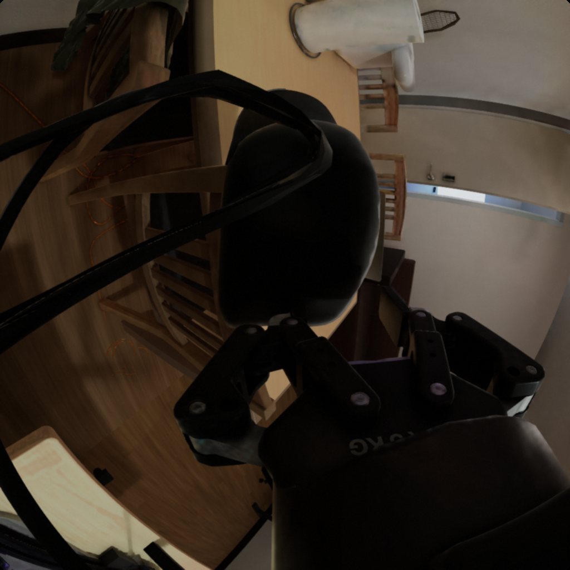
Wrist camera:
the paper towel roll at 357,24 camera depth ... 39.0 centimetres
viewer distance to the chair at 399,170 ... 126.0 centimetres
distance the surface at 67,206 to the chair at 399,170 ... 150.1 centimetres
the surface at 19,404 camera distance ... 65.0 centimetres
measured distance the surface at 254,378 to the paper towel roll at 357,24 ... 67.8 centimetres
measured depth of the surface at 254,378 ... 12.1 centimetres
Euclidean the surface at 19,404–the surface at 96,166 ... 98.8 centimetres
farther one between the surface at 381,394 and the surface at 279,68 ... the surface at 279,68
